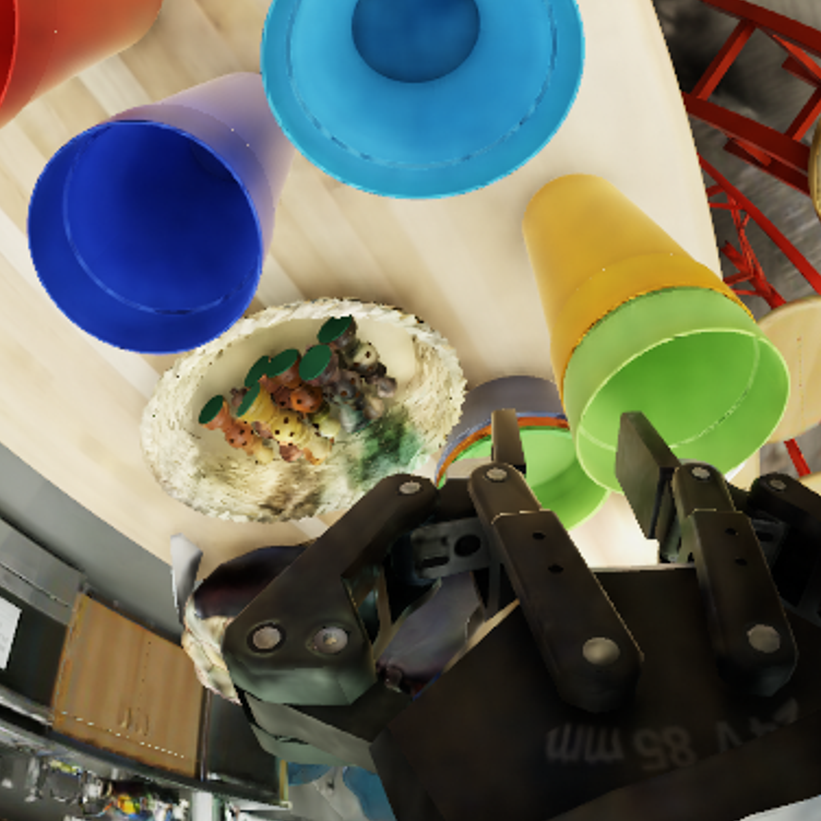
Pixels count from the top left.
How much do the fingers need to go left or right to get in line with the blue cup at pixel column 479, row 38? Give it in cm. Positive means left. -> 2.3
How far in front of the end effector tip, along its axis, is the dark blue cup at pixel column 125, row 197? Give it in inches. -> 3.0
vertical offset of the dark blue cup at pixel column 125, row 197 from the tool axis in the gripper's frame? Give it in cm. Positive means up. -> 8.4
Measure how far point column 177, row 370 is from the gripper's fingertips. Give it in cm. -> 25.8
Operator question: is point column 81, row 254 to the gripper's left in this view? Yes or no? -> yes
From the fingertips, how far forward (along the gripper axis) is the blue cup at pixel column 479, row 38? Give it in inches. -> 5.7
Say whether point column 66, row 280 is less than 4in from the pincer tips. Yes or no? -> no
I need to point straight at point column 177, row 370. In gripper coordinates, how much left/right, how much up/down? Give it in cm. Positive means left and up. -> [20.8, -2.2]
